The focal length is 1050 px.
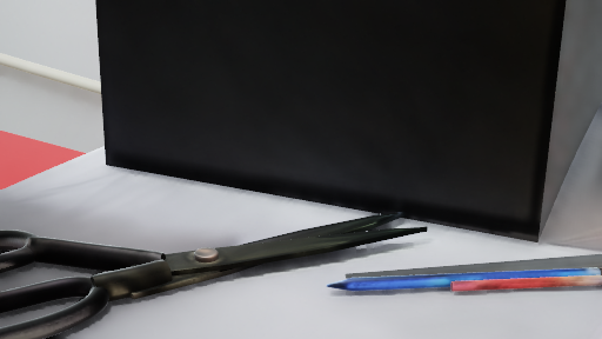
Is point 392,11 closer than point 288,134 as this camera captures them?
Yes

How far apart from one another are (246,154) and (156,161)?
60mm

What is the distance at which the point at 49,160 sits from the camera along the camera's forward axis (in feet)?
4.628

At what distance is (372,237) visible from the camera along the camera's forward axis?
52.7 centimetres

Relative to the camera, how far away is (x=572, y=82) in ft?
1.875

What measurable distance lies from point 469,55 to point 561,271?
115mm

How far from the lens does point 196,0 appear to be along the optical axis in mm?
573

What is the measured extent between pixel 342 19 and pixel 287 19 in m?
0.032

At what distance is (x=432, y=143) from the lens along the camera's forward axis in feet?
1.791

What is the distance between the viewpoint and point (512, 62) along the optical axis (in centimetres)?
51.5

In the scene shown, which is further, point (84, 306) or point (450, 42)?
point (450, 42)

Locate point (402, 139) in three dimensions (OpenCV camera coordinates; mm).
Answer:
(54, -16, 552)

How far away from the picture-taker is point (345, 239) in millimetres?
524

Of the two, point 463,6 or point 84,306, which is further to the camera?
point 463,6

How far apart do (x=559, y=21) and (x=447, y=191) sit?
0.108 metres

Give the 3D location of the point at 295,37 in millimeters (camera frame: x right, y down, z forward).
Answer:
(-3, -70, 557)

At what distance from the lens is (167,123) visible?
60.8cm
